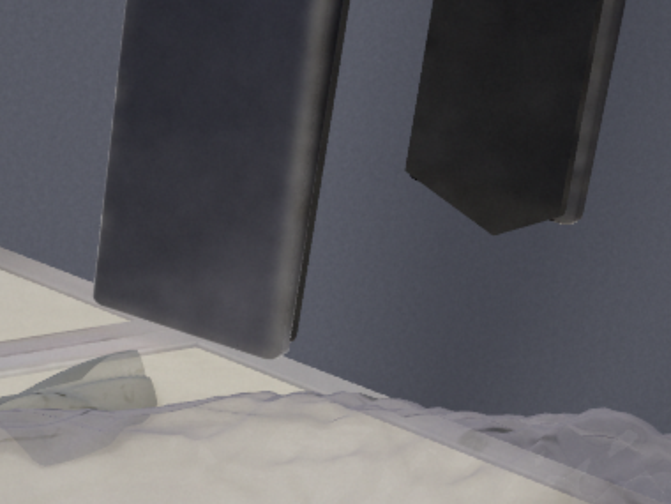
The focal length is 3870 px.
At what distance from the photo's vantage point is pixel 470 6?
52.8 centimetres

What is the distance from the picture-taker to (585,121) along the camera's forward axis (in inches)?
20.70

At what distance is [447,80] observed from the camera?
532mm

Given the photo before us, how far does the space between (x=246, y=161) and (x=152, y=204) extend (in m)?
0.015

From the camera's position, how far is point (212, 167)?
0.454 m

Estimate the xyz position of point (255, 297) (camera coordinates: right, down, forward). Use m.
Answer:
(-0.009, 0.005, 0.456)

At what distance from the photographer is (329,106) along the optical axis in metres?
0.453

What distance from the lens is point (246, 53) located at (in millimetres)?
448

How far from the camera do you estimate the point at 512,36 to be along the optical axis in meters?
0.526

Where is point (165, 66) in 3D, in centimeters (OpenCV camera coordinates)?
(-2.0, -2.2, 45.4)

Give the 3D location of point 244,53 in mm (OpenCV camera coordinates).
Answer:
(-11, -23, 448)

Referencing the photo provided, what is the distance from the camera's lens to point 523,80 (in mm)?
526

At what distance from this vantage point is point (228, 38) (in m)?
0.449
